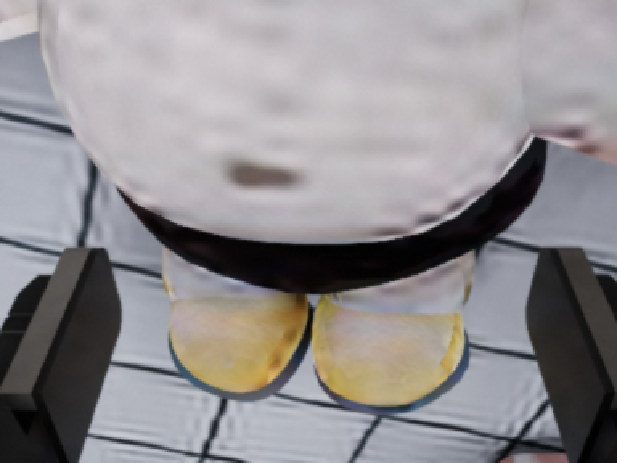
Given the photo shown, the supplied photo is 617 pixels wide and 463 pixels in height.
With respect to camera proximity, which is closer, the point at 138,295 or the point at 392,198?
the point at 392,198

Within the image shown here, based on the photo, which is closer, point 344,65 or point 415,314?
point 344,65

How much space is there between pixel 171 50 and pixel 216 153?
0.016m

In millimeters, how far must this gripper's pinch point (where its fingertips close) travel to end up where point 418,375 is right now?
32

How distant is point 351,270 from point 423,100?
0.154ft

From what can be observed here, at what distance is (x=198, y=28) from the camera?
0.087m

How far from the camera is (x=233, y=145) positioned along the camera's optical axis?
0.096m

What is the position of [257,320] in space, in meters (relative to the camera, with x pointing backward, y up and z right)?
(-0.148, -0.019, -0.011)

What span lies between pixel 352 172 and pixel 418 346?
62 mm

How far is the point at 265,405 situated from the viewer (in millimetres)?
216

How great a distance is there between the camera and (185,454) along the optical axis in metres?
0.232

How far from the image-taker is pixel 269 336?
0.147 m

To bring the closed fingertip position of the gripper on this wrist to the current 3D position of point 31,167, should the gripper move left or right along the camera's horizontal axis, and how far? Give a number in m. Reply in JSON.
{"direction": "left", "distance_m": 0.068}

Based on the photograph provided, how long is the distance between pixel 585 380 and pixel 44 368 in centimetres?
8.6

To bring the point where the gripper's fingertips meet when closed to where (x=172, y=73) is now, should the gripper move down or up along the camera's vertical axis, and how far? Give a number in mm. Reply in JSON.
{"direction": "up", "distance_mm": 27}

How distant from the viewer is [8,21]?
110mm

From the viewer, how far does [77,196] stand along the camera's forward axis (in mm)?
167

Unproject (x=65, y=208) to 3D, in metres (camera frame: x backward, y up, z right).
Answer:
(-0.169, 0.006, -0.059)

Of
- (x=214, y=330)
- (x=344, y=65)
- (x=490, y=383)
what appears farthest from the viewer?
(x=490, y=383)

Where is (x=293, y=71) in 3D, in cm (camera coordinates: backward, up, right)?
(-8.9, 2.1, -0.2)

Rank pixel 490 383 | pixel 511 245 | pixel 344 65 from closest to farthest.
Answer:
pixel 344 65
pixel 511 245
pixel 490 383

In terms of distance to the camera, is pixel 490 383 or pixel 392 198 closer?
pixel 392 198

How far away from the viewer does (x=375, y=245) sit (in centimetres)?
12.5

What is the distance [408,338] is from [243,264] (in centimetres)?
4.1

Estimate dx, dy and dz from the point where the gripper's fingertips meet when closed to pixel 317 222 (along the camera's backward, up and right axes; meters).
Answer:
(0.035, 0.008, -0.002)

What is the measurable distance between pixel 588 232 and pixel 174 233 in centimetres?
10.4

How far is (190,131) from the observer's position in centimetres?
9.5
